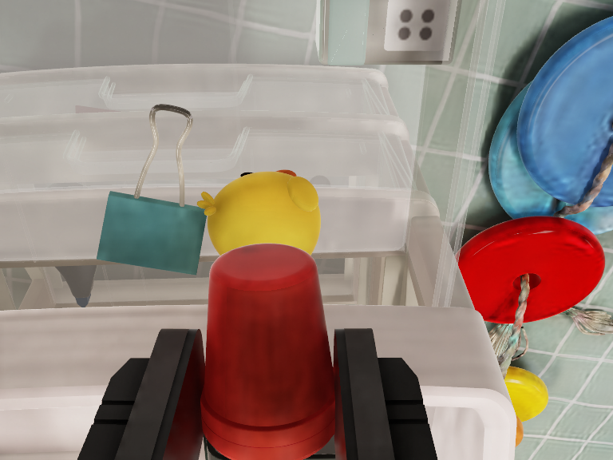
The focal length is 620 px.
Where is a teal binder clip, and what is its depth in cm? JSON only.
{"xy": [165, 231], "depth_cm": 20.1}
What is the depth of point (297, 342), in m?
0.103
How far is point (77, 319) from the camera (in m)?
0.163
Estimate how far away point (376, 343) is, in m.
0.159
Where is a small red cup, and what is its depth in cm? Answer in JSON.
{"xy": [263, 315], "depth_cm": 10.0}
